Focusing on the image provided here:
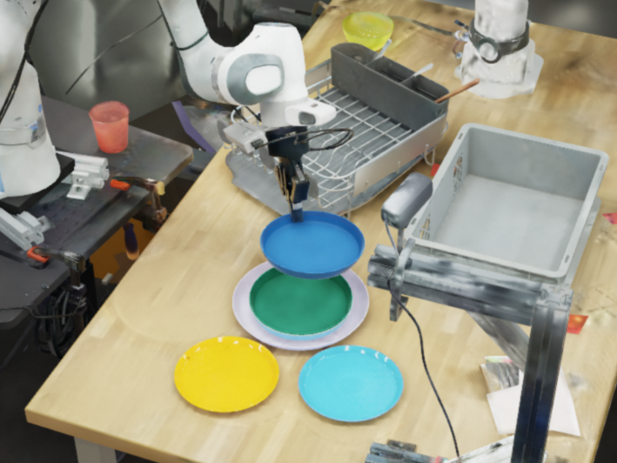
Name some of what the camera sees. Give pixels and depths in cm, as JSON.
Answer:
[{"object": "red plastic cup", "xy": [110, 127], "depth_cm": 256.8}, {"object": "yellow orange plate", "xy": [225, 363], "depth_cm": 222.4}, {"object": "cutlery caddy", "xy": [361, 68], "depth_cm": 268.5}, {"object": "blue plate", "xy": [316, 254], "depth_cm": 226.6}]

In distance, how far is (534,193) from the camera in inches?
102.05

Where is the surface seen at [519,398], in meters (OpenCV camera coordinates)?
(0.349, 0.276, 2.144)

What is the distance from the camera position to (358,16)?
9.986 feet

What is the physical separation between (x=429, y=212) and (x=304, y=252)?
0.275m

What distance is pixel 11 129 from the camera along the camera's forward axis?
231.7cm

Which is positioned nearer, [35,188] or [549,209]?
[35,188]

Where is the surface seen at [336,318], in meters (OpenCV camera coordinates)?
(0.049, 0.155, 2.299)

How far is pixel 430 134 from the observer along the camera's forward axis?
101.84 inches

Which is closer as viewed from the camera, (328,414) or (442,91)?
(328,414)

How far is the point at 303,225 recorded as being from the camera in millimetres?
2334

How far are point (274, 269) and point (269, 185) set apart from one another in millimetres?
266

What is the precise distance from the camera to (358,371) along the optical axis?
2.209m

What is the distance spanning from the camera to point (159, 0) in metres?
2.156

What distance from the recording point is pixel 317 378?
2.197 metres

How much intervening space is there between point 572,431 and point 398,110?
0.841m

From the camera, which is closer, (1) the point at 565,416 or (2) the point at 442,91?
(1) the point at 565,416

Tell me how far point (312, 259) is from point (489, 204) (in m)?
0.480
